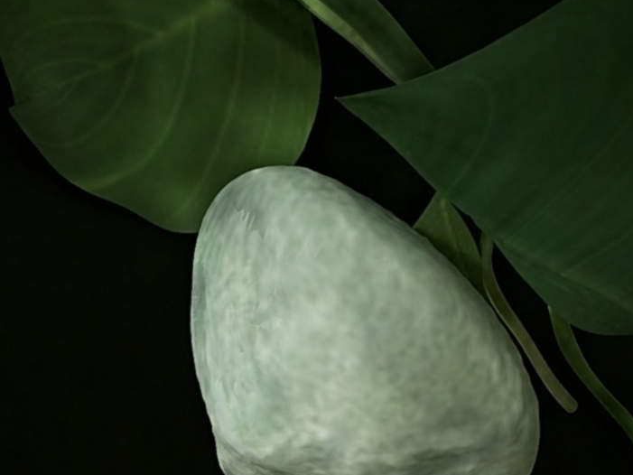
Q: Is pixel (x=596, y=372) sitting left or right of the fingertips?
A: right
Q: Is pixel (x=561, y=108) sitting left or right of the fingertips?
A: right
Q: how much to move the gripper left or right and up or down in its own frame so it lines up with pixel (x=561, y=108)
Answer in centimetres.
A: 2.8 right, 5.3 up
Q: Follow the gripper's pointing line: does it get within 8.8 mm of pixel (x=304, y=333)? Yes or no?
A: no
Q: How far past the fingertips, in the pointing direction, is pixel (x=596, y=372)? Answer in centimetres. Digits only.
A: 7.9
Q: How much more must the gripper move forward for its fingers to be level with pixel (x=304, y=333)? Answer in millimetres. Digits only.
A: 10
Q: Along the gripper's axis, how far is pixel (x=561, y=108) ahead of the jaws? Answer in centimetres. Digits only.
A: 1.7
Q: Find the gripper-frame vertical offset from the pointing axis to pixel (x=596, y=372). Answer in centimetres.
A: 5.0 down
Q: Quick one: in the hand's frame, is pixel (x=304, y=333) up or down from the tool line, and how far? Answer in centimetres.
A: 1.9 up
